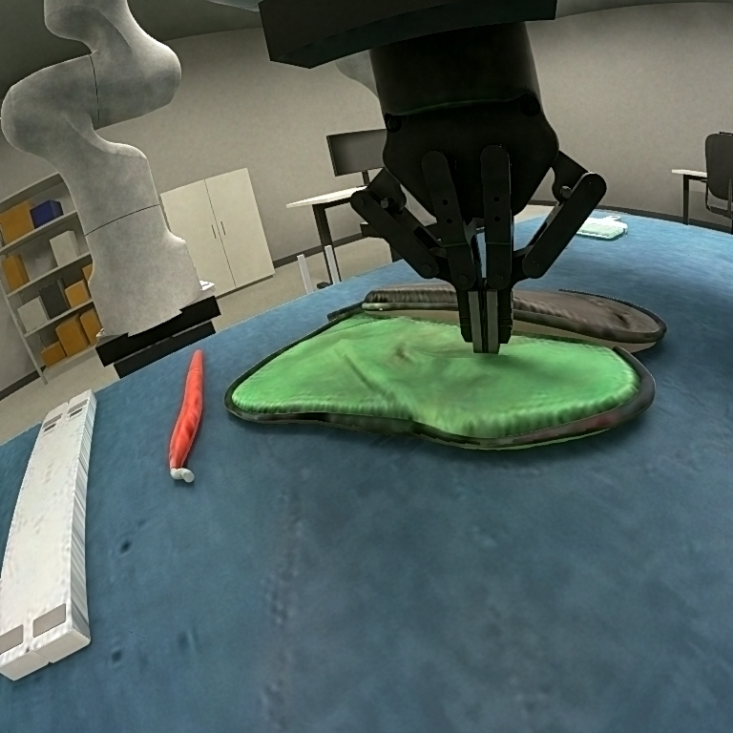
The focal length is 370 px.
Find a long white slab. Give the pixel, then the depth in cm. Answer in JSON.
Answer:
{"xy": [38, 536], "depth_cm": 13.4}

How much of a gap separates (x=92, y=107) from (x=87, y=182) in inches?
3.91

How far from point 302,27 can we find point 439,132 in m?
0.081

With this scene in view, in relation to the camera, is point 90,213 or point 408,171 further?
point 90,213

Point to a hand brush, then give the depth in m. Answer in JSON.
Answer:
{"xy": [609, 225], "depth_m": 0.471}

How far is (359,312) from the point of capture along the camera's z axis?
1.074 feet

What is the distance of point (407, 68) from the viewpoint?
11.2 centimetres

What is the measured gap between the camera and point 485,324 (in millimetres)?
185

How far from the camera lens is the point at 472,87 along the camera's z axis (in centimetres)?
10.7

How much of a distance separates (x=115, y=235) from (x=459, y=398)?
0.419 m

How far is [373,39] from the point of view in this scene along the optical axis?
89 millimetres

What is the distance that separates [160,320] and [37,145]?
11.24 inches

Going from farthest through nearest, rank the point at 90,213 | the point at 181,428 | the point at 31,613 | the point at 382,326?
the point at 90,213 > the point at 382,326 > the point at 181,428 > the point at 31,613

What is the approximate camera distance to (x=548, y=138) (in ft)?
0.408

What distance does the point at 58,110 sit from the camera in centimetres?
24.7

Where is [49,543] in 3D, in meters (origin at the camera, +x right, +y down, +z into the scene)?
(-0.167, 0.093, 0.130)

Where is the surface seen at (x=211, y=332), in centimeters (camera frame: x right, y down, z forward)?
(-19.6, -4.3, 44.3)

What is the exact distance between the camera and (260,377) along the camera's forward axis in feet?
0.831
